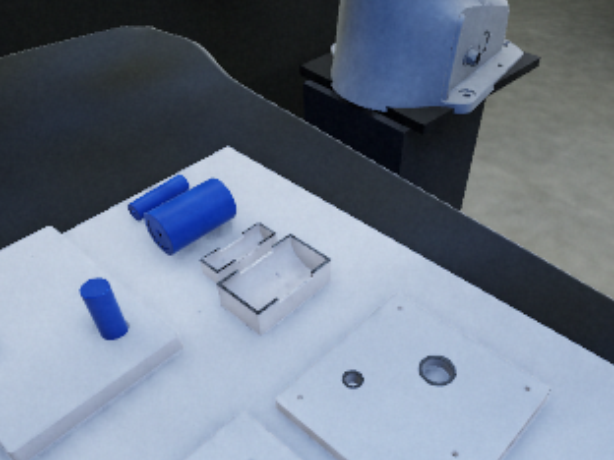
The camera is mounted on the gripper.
Q: Please work out how wide the large blue cylinder at (172, 230) is. Measure in mm. Reply in plain English.
A: The real width of the large blue cylinder at (172, 230) is roughly 32 millimeters.
Q: how big is the large blue cylinder at (172, 230) lengthwise
Measure in mm. Reply in plain English.
A: The real-world length of the large blue cylinder at (172, 230) comes to approximately 65 millimeters.
Q: between the large blue cylinder at (172, 230) and the blue cylinder at (109, 325) which is further from camera
Reply in plain English.
A: For the large blue cylinder at (172, 230) versus the blue cylinder at (109, 325), the deeper object is the large blue cylinder.
